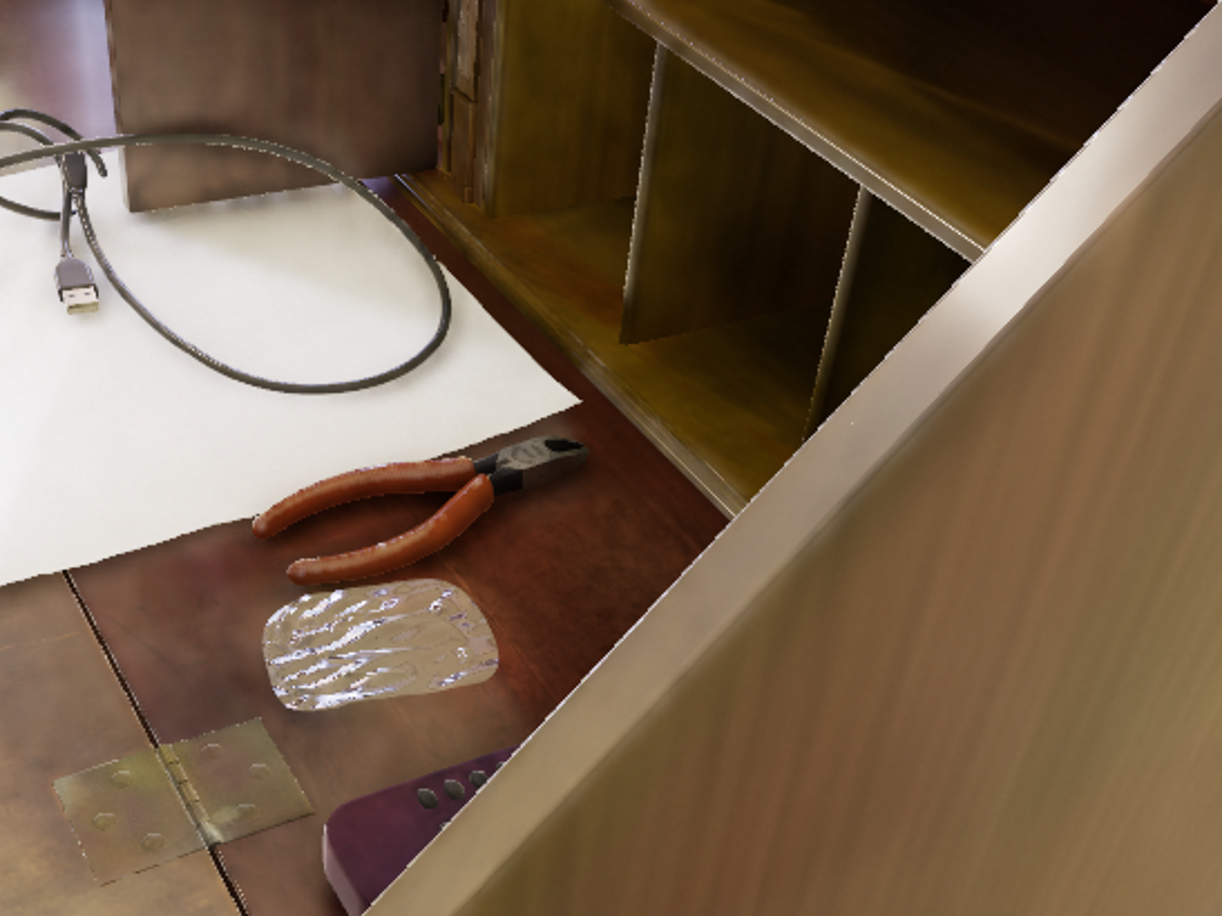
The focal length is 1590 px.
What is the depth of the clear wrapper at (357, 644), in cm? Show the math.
True size: about 7.2 cm
Endpoints: (265, 659), (488, 625)
Apparent size = sqrt((488 - 265)^2 + (659 - 625)^2) = 226 px
Depth = focal length * true size / apparent size = 1590 * 7.2 / 226 = 50.7 cm
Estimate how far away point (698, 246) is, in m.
0.635
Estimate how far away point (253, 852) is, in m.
0.435
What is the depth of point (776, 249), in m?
0.659
